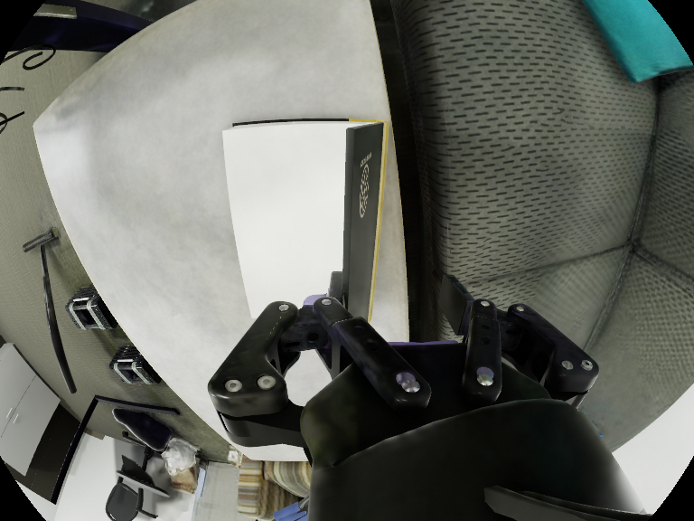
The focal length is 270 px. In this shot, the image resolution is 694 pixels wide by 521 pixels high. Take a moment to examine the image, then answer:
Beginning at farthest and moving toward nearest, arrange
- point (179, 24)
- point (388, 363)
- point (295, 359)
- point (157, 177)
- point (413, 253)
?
point (413, 253)
point (157, 177)
point (179, 24)
point (295, 359)
point (388, 363)

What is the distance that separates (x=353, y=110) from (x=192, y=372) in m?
0.552

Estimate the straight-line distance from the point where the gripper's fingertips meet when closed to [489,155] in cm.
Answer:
27.2

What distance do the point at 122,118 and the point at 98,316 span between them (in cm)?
98.0

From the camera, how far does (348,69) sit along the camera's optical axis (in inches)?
9.31

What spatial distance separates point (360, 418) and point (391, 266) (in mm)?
304

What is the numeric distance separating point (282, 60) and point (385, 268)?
0.927 feet

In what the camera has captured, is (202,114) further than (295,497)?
No

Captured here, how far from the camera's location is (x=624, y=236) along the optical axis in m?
0.429

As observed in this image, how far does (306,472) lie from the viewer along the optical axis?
96.6 centimetres

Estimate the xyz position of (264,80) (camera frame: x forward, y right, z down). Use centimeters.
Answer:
(23.8, -8.7, -18.9)

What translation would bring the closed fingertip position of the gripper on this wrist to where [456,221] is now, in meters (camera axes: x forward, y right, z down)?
(0.221, 0.139, -0.074)

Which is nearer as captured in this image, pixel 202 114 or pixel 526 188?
pixel 202 114

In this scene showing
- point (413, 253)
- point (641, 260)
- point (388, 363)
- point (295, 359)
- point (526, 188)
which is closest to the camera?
point (388, 363)

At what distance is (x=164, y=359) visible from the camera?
45.7cm

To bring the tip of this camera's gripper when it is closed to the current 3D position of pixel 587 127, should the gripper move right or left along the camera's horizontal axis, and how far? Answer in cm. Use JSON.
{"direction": "right", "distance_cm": 34.9}

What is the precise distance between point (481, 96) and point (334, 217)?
9.58 inches

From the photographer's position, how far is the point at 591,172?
0.324 metres

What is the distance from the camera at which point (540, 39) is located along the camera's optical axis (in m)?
0.208

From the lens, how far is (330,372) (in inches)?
4.31

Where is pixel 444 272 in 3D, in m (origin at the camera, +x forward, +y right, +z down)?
(0.464, 0.172, 0.022)

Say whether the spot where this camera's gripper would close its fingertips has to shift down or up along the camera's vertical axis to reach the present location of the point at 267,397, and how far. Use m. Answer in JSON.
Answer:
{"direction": "down", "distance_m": 0.024}

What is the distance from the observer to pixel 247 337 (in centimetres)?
9.2

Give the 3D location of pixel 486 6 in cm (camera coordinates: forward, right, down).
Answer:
(19.8, 16.8, -30.5)

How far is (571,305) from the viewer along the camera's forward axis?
52.8 centimetres

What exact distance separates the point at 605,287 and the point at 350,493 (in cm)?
85.5

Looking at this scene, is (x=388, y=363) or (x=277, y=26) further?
(x=277, y=26)
